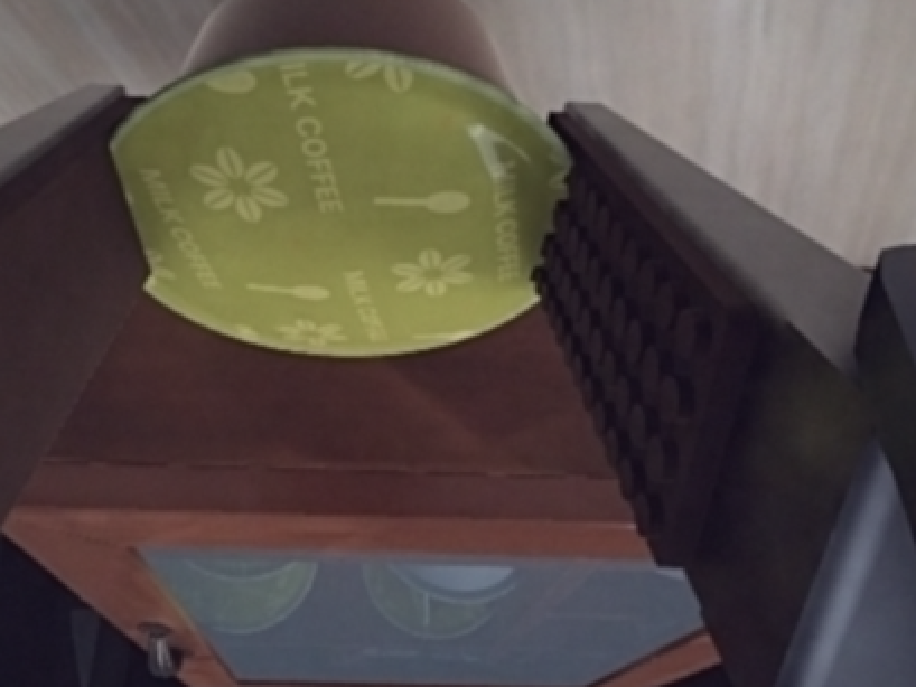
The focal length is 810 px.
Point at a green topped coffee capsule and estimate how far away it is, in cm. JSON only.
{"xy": [368, 180], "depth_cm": 8.0}
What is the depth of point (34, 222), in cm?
6.2
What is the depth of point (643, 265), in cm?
5.8
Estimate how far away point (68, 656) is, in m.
0.62
